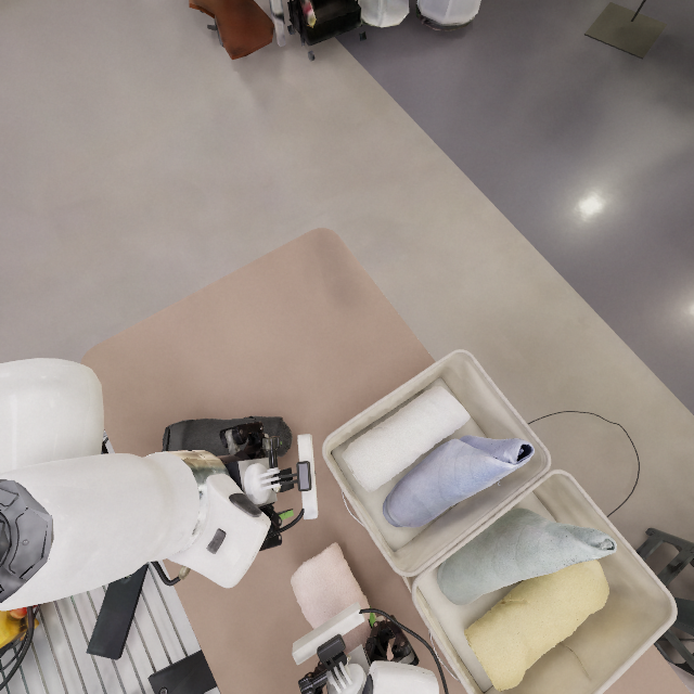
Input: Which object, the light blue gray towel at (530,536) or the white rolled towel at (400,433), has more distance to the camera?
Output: The white rolled towel
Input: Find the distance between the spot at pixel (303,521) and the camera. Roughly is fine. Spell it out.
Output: Sixty-seven centimetres
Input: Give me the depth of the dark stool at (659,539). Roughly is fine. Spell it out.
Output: One hundred thirty-seven centimetres
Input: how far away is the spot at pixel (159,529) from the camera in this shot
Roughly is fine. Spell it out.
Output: Twenty-eight centimetres
